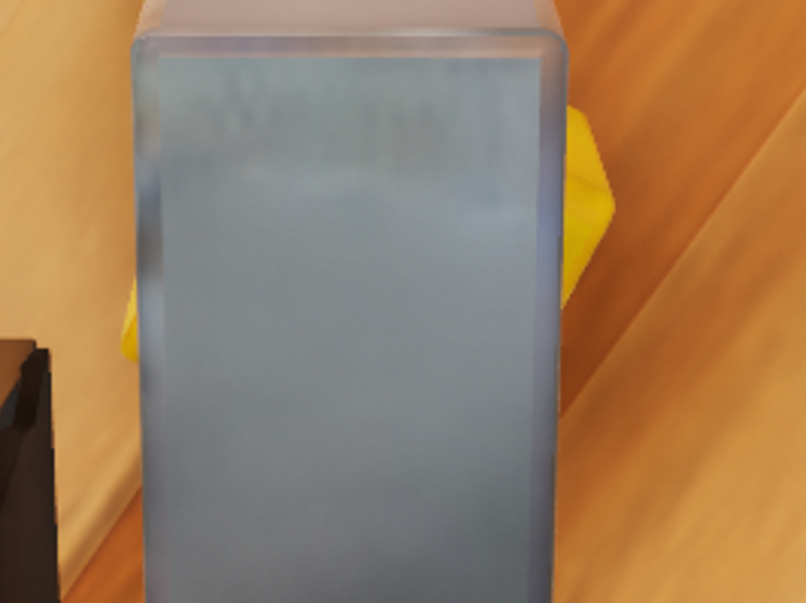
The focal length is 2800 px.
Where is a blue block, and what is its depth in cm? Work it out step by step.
Position in the image: (431, 225)
Edges: (136, 313), (559, 313)
Apparent size = 559 - 136 = 423 px
Actual size ≈ 2.9 cm
Depth = focal length · actual size / apparent size = 2800 · 2.9 / 423 = 19.2 cm
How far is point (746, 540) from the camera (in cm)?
26.2
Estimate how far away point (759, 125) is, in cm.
24.9
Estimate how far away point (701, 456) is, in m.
0.259
